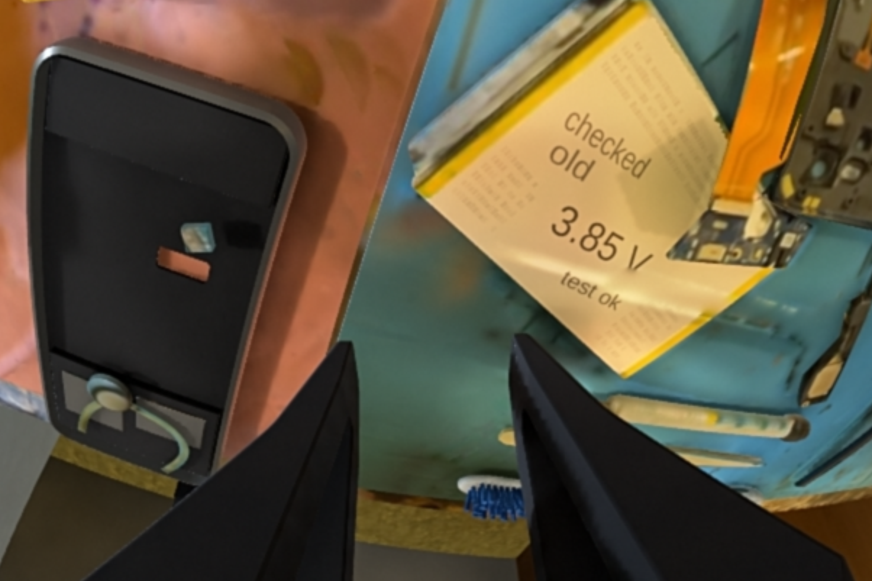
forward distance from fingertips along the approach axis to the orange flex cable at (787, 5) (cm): 2.9
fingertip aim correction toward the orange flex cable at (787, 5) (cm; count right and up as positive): (+8.1, +7.0)
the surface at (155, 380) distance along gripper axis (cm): 3.3
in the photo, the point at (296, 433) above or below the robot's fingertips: below
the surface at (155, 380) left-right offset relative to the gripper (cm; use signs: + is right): -8.6
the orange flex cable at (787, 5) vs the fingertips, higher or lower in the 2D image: higher
